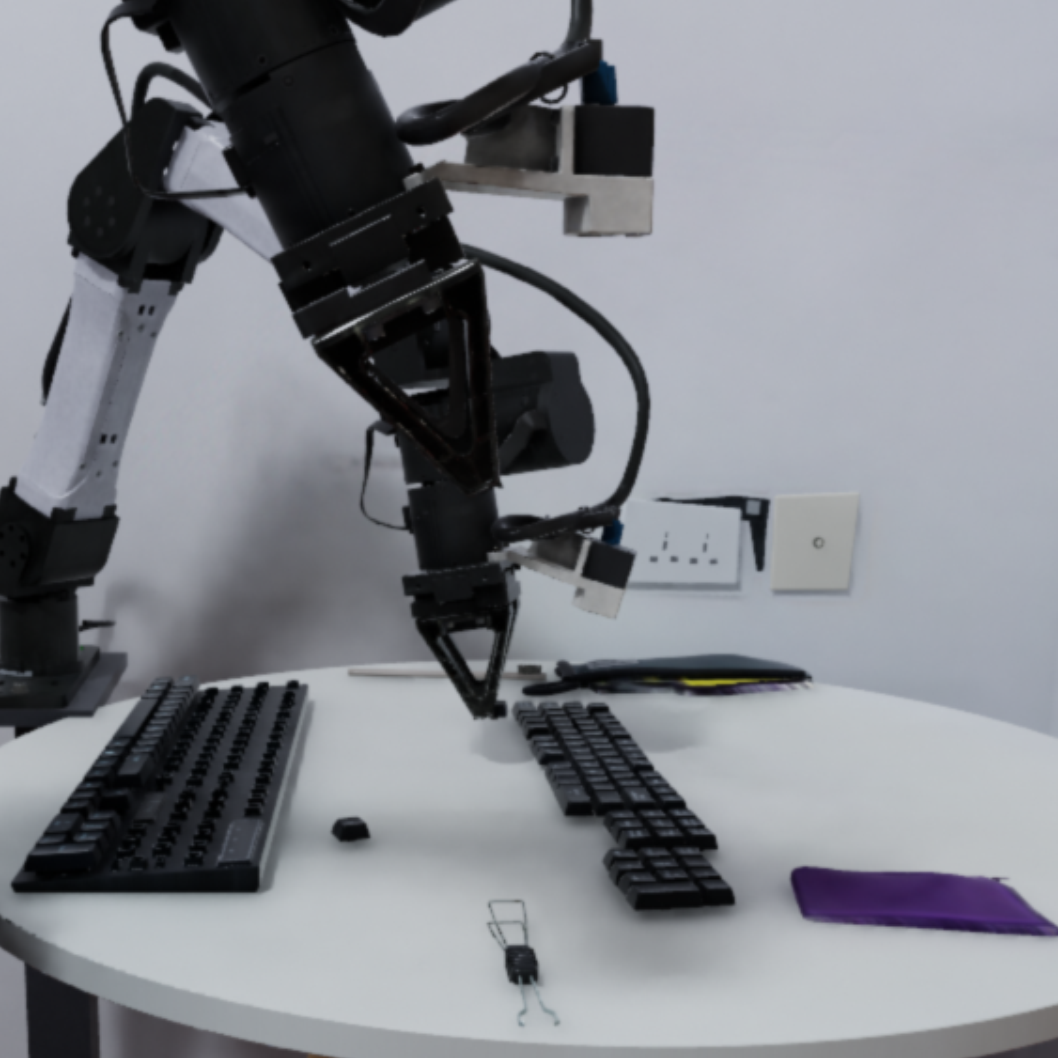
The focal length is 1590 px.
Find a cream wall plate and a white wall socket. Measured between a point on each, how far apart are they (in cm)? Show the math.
Cream wall plate: pixel (814, 545), depth ≈ 145.8 cm
White wall socket: pixel (679, 530), depth ≈ 144.3 cm
Offset across the image ≈ 12.6 cm
Depth offset = 145.8 - 144.3 = 1.5 cm
Total distance = √(offset across the image² + depth offset²) = √(12.6² + 1.5²) = 12.7 cm
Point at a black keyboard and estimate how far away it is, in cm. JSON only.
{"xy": [209, 825], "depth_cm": 87.4}
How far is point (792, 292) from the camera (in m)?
1.41
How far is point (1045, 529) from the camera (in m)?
1.48
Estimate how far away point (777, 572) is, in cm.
146.3
